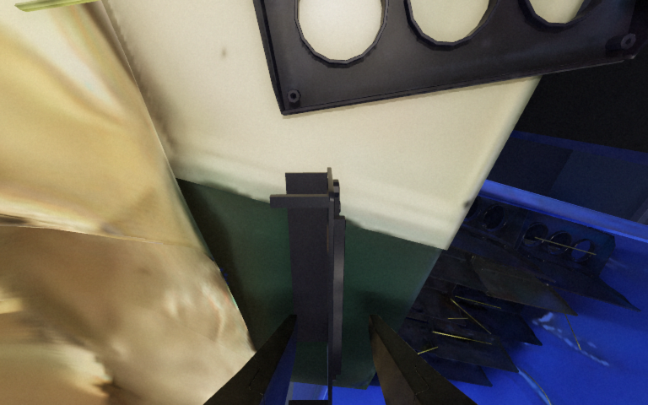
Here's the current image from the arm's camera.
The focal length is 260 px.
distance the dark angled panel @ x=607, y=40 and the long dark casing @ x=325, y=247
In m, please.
0.180 meters
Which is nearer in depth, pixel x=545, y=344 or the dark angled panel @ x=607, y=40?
the dark angled panel @ x=607, y=40
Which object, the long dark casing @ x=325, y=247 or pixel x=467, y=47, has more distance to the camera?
the long dark casing @ x=325, y=247
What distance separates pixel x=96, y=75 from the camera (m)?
0.102 meters
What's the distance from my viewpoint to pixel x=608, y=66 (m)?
0.359 meters
